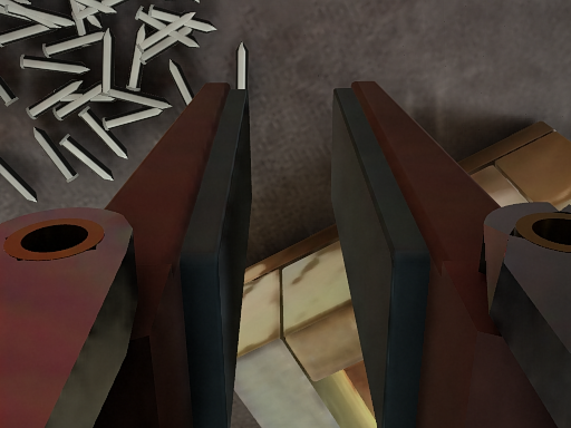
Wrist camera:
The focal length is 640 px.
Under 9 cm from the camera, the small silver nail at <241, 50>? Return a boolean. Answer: False
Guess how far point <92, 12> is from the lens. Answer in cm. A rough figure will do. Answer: 13 cm
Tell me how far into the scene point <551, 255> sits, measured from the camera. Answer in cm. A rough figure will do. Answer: 4 cm
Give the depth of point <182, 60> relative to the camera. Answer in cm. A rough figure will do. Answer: 14 cm
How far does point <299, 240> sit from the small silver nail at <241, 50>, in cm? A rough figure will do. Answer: 5 cm
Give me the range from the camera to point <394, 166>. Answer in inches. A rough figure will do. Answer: 3 in
